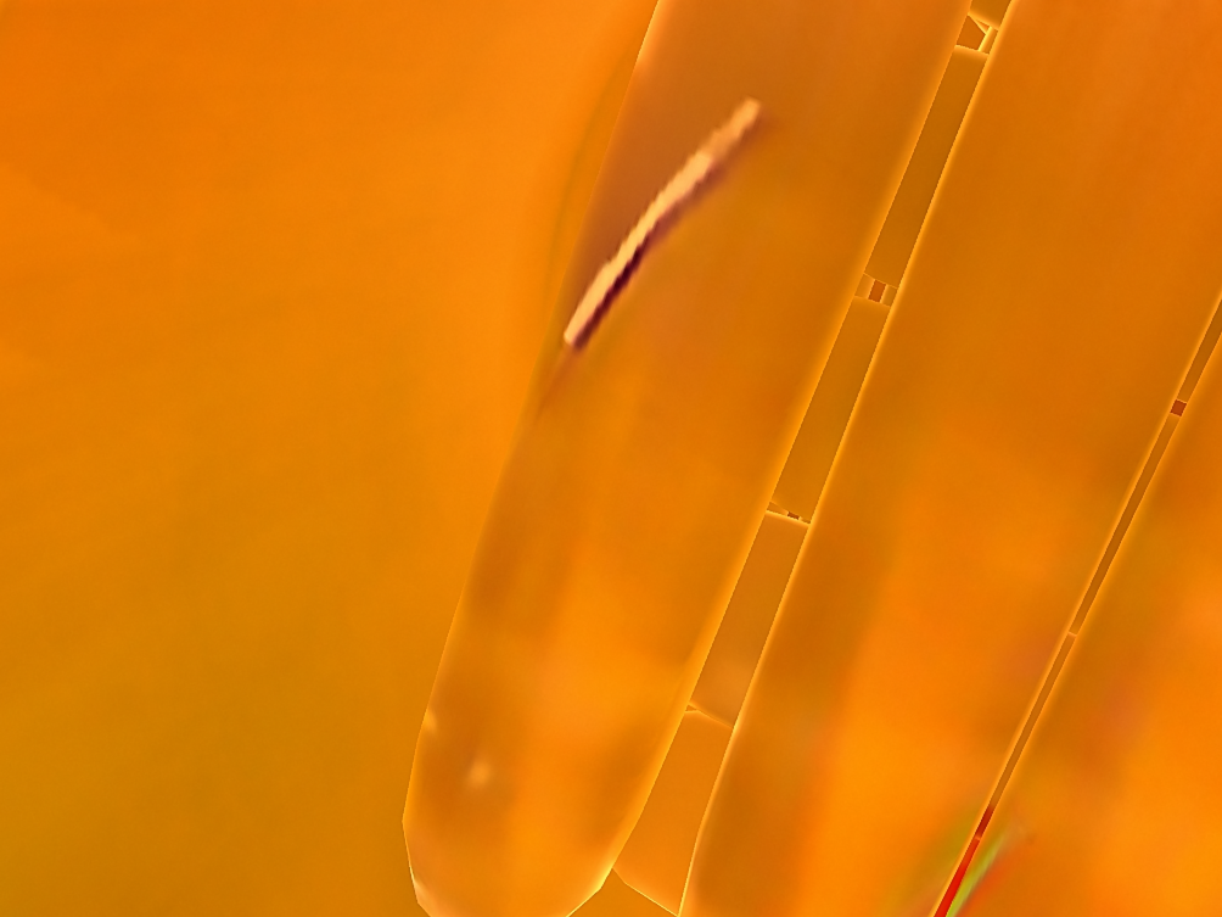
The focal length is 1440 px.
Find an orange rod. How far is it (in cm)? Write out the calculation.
Position in the image: (852, 728)
Endpoints: (848, 422), (1116, 529)
Apparent size = sqrt((1116 - 848)^2 + (529 - 422)^2) = 289 px
Actual size: about 5.0 cm
Distance from the camera = focal length * actual size / apparent size = 1440 * 5.0 / 289 = 24.9 cm
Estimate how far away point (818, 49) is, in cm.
22.8
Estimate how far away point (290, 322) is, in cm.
31.8
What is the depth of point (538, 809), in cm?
28.3
